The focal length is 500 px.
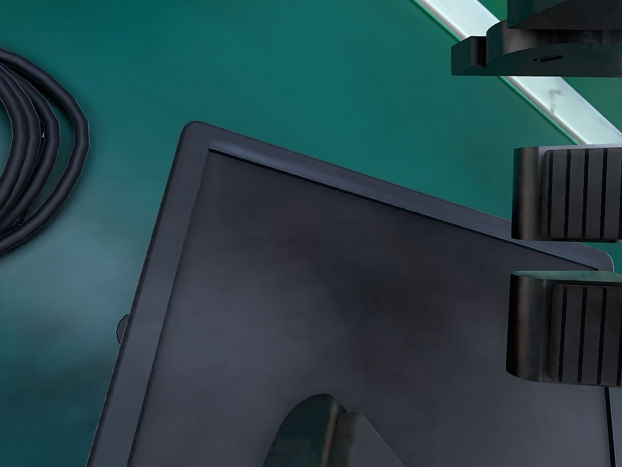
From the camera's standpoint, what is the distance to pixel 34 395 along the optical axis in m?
0.215

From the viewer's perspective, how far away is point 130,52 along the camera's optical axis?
0.872ft

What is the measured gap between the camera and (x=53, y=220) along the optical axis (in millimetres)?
233

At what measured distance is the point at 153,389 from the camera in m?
0.121

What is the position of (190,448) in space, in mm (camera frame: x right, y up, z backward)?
(-29, -51, -120)

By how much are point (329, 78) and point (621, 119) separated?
29.7 centimetres

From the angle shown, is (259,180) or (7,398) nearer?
(259,180)

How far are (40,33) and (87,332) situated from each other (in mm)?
149

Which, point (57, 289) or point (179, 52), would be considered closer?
point (57, 289)

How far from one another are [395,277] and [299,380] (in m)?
0.044

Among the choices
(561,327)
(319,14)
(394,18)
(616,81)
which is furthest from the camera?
(616,81)

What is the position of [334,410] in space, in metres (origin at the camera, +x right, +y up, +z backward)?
(0.004, -0.031, -0.086)

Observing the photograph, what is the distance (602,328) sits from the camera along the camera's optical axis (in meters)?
0.104

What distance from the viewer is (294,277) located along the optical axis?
0.470 feet

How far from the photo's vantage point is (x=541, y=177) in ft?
0.392

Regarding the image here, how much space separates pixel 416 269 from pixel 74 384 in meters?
0.162

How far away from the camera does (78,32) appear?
0.256 m
